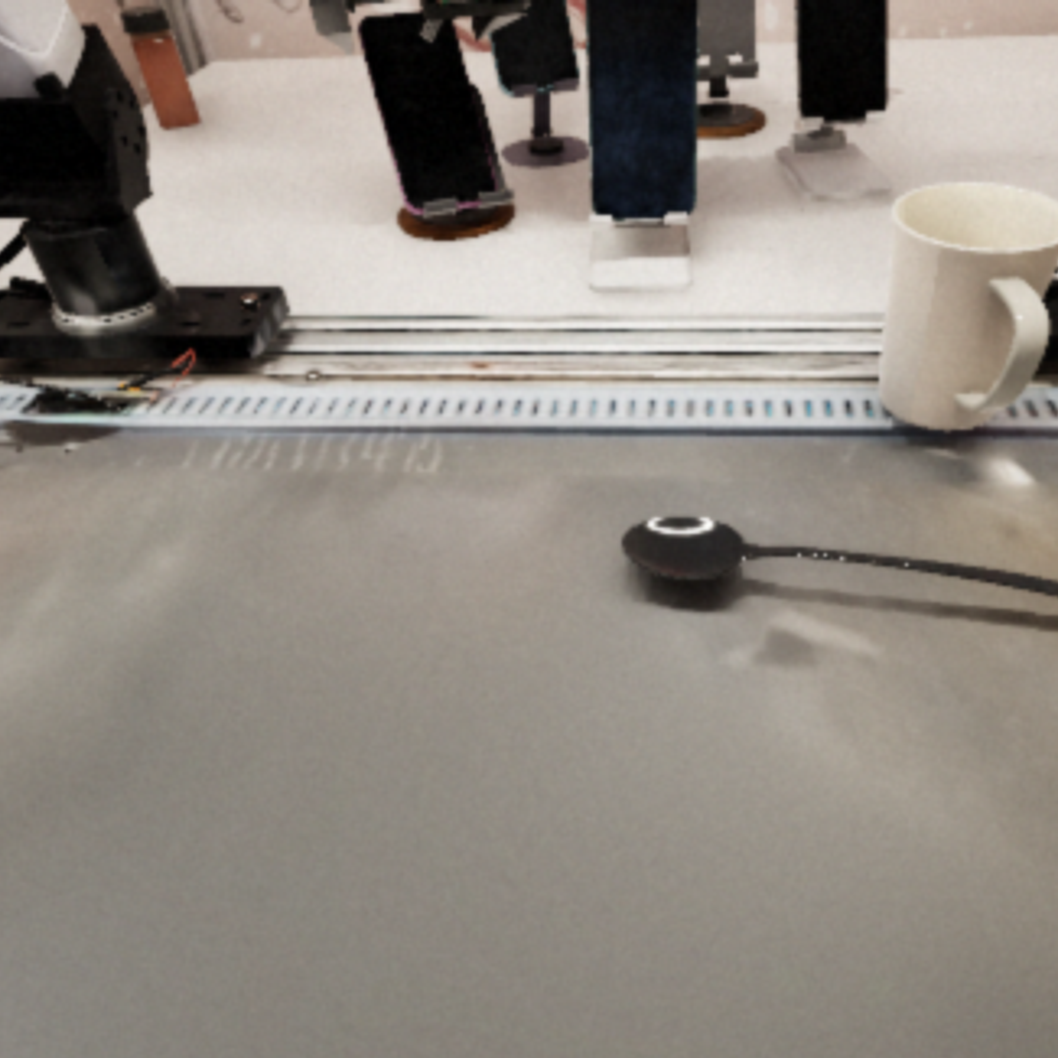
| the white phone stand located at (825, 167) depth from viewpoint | 75.1 centimetres |
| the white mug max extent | 12.1 centimetres |
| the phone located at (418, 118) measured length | 14.0 centimetres |
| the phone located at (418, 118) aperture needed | 7.2 centimetres |
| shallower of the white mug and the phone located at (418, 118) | The white mug |
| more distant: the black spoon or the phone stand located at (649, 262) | The phone stand |
